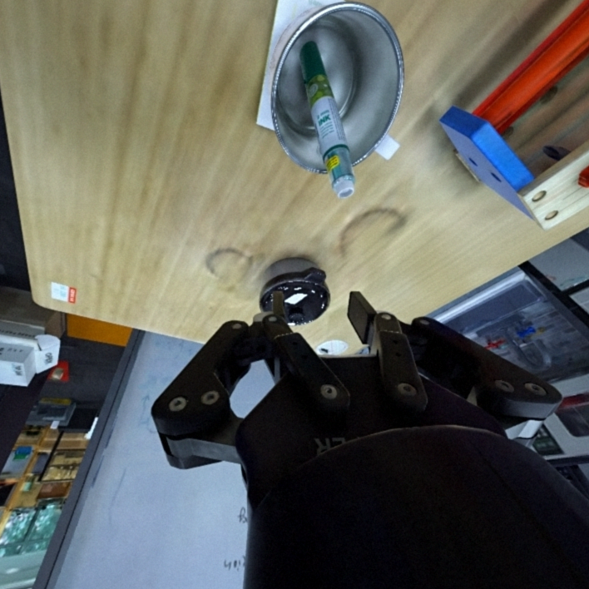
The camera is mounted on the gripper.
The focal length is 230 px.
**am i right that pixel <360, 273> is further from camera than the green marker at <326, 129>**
yes

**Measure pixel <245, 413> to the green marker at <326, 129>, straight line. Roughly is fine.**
1.10 m

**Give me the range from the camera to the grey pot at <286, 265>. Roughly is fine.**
0.38 m

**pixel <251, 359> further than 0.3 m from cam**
no

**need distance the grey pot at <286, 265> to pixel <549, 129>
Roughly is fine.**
0.35 m

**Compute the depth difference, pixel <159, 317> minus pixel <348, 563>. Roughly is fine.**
0.46 m

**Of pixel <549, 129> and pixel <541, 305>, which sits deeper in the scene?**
pixel <541, 305>

